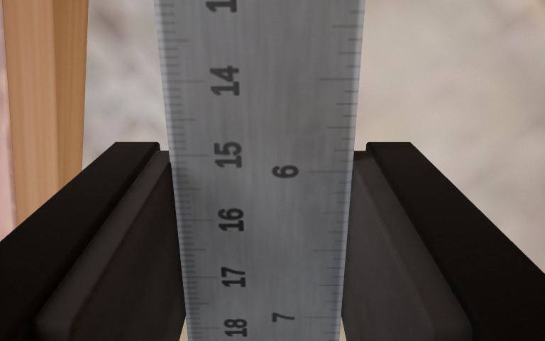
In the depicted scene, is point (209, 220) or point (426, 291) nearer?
point (426, 291)

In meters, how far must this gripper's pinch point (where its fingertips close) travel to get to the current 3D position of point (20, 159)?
0.086

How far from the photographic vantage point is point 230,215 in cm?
6.1

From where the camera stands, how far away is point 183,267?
6.4cm

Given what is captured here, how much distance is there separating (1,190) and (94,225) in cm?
9.7

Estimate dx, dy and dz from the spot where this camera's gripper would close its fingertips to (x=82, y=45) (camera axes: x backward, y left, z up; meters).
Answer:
(-0.078, 0.064, 0.052)

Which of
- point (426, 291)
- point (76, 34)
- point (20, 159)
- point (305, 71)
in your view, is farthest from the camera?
point (76, 34)

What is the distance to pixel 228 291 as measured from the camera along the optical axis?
0.066 m

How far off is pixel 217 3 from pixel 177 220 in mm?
30

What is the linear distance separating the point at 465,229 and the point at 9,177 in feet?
0.390

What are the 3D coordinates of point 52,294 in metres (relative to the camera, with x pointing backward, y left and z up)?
(-0.032, 0.017, -0.009)

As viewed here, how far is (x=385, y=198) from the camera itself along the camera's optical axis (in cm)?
4.7

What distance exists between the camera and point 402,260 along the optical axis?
37mm

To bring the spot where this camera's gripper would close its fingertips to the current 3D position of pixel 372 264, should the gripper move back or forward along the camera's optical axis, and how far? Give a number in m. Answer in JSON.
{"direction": "back", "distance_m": 0.021}

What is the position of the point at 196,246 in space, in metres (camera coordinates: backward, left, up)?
(-0.063, 0.011, -0.011)

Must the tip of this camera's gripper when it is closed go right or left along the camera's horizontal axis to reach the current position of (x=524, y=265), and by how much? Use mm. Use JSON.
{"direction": "right", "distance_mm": 22}

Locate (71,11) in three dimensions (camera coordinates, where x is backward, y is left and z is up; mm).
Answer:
(-134, 64, 50)

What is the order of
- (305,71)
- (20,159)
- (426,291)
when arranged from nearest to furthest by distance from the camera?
(426,291), (305,71), (20,159)

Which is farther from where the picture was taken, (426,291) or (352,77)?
(352,77)

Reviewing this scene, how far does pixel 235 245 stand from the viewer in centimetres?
6.3

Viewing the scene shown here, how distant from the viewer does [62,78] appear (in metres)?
0.137

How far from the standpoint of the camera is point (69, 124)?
146mm

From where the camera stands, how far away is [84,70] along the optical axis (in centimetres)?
15.0

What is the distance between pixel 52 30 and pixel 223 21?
9.7cm

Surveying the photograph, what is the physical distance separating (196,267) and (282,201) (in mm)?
17
